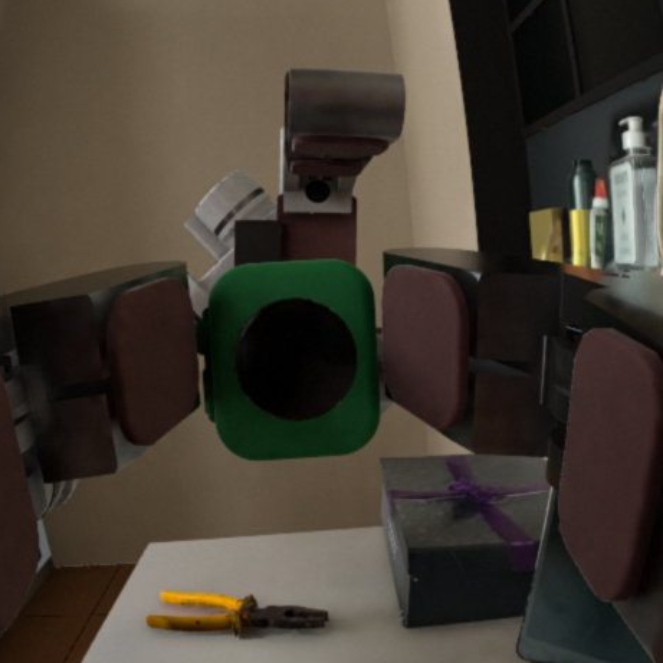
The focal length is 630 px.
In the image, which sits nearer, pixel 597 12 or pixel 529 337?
pixel 529 337

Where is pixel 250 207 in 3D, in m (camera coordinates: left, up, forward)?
(0.075, 0.119, 0.592)

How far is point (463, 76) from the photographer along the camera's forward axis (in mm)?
1349

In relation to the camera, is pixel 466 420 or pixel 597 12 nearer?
pixel 466 420

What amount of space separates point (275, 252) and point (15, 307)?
9.36 inches

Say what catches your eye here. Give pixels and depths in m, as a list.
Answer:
- yellow handled pliers (262, 619): 0.610 m

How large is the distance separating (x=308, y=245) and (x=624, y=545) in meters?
0.29

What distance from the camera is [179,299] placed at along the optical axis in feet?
0.41

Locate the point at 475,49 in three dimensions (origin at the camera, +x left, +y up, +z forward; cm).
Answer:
(-32.7, 65.7, 134.2)

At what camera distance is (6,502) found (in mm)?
66

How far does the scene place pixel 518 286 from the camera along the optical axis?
0.340ft

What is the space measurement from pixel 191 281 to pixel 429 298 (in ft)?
1.65

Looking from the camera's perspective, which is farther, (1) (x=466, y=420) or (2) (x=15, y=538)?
(1) (x=466, y=420)

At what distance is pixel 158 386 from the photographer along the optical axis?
11.8 cm

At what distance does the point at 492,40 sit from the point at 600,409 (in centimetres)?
148.7

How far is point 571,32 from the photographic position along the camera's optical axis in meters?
1.01

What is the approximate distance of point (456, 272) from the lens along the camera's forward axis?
111 mm

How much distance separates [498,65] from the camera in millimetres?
1347
